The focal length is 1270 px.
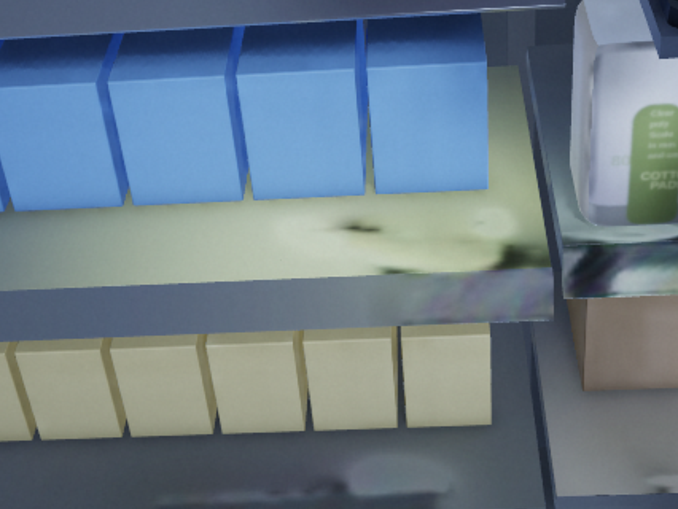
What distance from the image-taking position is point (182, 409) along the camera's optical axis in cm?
117.2

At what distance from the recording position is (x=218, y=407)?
46.04 inches

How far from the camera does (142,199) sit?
40.39 inches

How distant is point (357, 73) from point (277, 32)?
76 millimetres

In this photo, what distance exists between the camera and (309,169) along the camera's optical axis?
1.003 m

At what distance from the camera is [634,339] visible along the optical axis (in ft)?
3.704

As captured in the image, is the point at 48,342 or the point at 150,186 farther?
the point at 48,342

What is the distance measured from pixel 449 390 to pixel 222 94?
1.176ft

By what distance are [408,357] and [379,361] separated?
1.02 inches

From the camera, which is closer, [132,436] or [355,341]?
[355,341]

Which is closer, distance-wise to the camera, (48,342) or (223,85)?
(223,85)

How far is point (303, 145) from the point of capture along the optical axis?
0.989m

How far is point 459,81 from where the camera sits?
949 millimetres

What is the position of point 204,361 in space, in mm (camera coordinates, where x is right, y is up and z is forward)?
(-122, -98, 1161)

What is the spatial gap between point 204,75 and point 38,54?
14.6 centimetres

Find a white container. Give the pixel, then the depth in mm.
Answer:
(650,175), 884 mm

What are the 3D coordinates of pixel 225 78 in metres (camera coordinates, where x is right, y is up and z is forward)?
(-0.086, 0.133, 0.956)

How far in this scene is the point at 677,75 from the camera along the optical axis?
83.5cm
